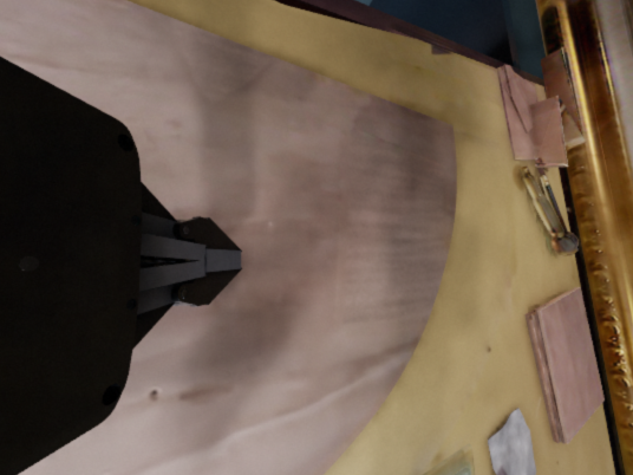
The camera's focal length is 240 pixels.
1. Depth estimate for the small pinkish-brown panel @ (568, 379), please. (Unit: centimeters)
31.3 centimeters
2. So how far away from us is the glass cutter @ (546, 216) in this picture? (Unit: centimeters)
34.0 centimeters
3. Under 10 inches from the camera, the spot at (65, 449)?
yes
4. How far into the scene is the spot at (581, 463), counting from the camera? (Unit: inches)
13.3 inches
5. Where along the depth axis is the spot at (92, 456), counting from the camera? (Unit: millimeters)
148 millimeters
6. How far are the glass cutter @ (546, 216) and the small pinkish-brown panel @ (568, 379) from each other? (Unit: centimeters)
23.0 centimeters
